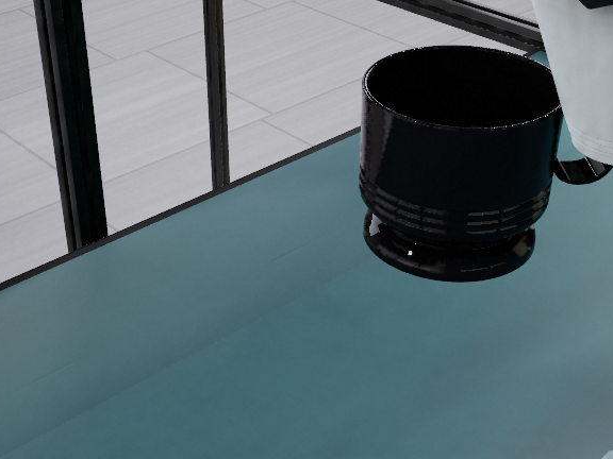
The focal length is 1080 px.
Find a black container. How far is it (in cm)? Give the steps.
Pixel: (475, 204)
Edge pixels: (359, 160), (611, 169)
Span in pixels = sqrt((611 - 359)^2 + (169 - 160)^2) = 252 px
Physical span ≈ 9.7 cm
Distance = focal length * physical span / span in pixels = 1080 * 9.7 / 252 = 41.6 cm
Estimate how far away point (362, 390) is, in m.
0.532
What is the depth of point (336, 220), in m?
0.667
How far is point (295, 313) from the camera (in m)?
0.587
